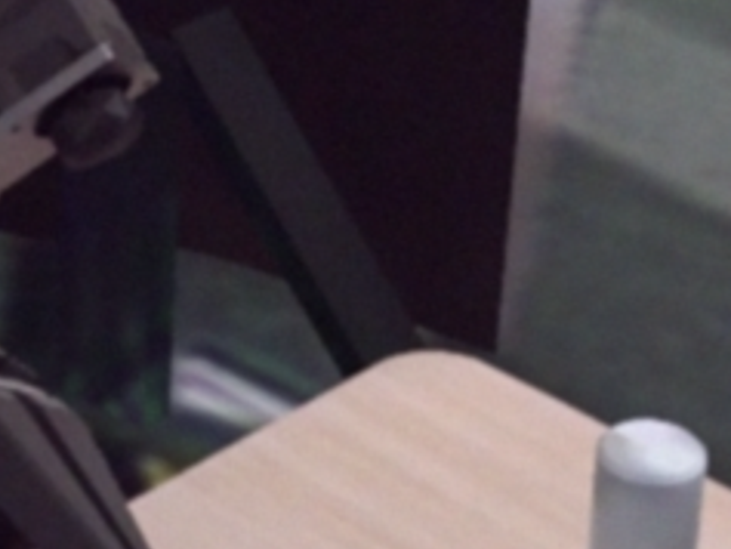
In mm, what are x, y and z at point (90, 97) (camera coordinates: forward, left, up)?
(705, 50, 33)

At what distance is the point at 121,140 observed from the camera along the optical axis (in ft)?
2.326

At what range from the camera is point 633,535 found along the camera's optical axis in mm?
706

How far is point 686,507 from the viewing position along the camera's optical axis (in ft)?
2.315

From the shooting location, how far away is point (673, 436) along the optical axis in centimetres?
71.2

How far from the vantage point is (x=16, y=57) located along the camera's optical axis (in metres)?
0.704

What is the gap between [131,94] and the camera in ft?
2.365

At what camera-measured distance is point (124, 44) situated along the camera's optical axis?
71.7 cm

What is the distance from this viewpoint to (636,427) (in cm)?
71.4

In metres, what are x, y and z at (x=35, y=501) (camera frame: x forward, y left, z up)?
(0.687, 0.059, -0.041)

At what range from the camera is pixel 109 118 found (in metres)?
0.703
